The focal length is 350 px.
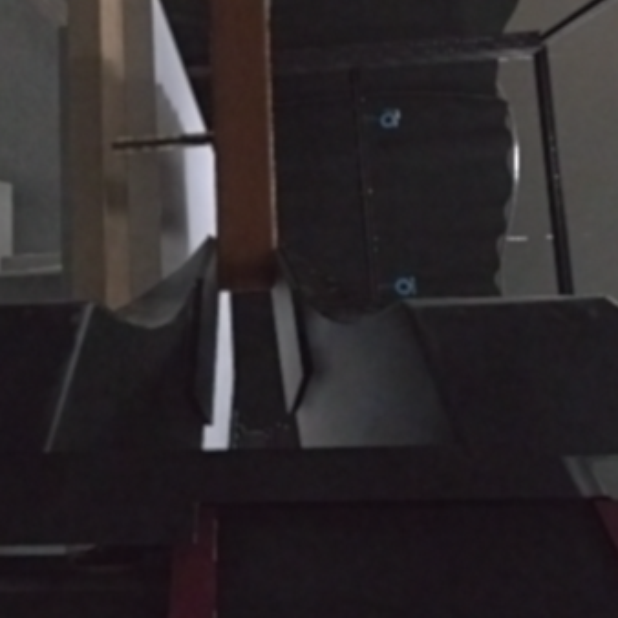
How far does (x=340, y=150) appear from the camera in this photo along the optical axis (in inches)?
67.28

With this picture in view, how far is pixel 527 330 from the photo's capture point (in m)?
0.04

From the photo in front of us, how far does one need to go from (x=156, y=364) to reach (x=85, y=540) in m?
0.03

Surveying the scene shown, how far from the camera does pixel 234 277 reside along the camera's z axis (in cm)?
11.8

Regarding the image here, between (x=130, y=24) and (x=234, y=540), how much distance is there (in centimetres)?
23.0

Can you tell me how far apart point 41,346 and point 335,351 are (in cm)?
4.4

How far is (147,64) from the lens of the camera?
0.486 ft

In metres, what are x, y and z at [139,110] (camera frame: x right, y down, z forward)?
(-0.095, -0.113, 0.154)

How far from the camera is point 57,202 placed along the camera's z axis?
37.73 inches

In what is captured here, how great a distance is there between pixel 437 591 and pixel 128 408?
32 mm

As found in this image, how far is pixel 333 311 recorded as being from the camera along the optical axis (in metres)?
0.07

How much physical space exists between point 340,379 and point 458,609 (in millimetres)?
34

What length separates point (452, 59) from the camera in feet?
5.02

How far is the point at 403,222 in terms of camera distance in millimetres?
1934

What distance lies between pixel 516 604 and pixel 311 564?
12 millimetres

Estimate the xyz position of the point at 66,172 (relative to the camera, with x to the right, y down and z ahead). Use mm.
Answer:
(-166, -94, 187)

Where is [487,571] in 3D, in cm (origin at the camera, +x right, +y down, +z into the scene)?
(1.0, 1.5, 3.0)

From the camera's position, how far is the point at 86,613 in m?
0.03
